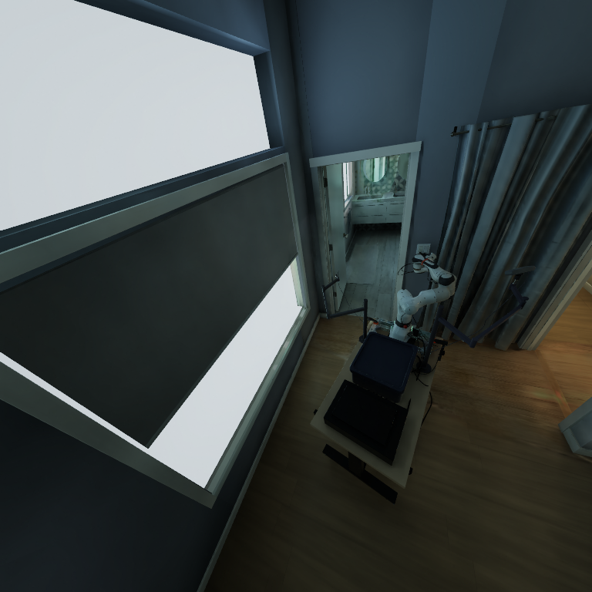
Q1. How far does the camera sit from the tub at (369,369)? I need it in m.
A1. Looks like 1.57 metres.

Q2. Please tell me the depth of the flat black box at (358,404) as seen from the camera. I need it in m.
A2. Roughly 1.44 metres.

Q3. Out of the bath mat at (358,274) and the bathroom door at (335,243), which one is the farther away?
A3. The farther one is the bath mat.

